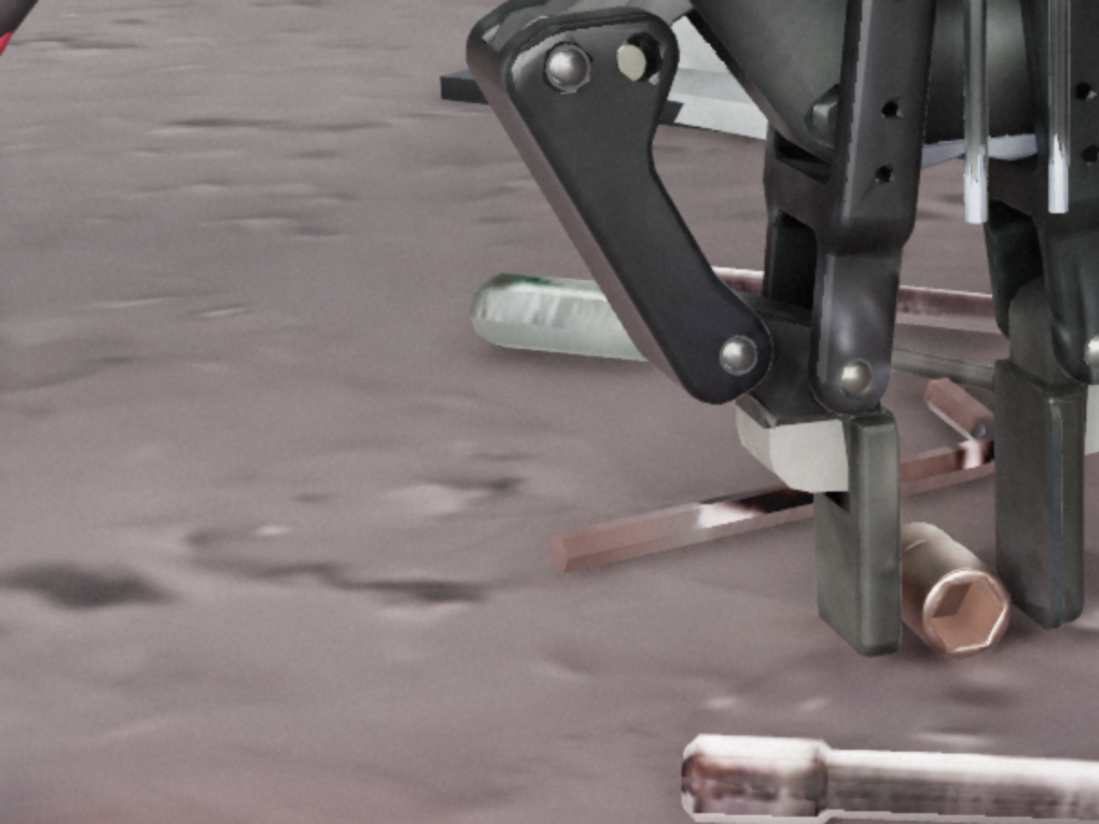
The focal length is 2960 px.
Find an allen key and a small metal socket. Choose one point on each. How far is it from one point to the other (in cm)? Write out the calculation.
Allen key: at (563, 550), depth ≈ 49.5 cm
Small metal socket: at (955, 588), depth ≈ 46.2 cm
Gap across the image ≈ 6.3 cm
Depth gap = 49.5 − 46.2 = 3.3 cm
Total distance = √(gap across the image² + depth gap²) = √(6.3² + 3.3²) = 7.1 cm
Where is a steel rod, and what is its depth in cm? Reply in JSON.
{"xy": [1029, 785], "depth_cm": 38.7}
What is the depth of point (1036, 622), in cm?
45.2
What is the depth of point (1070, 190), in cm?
41.8
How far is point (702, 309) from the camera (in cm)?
41.1
